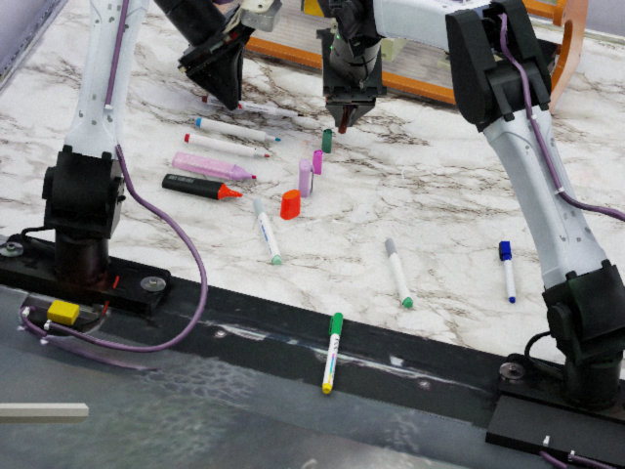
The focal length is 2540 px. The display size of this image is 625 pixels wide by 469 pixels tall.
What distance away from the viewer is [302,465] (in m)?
2.752

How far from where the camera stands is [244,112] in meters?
3.287

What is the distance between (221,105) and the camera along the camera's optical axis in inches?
129.07

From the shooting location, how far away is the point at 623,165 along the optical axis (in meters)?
3.240

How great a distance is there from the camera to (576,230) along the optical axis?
2784 mm

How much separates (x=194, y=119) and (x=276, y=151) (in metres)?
0.124

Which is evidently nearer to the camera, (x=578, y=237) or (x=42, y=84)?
(x=578, y=237)

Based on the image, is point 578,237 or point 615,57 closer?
point 578,237

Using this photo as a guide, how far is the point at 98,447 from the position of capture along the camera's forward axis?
2758mm

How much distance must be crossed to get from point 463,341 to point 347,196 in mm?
303

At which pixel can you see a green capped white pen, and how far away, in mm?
(333, 349), 2897 mm

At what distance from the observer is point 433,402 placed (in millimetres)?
2848

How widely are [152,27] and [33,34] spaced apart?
0.163 m

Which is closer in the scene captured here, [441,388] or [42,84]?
[441,388]

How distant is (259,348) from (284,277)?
0.140 m

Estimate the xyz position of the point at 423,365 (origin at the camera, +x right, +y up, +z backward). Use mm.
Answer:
(127, -150, -2898)

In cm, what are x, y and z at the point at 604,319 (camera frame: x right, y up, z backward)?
(31.8, -9.3, -277.0)

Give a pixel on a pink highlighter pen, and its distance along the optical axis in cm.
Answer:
[192,160], 316.9 cm

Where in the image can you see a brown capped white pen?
(277,111)

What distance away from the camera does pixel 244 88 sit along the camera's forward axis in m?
3.332
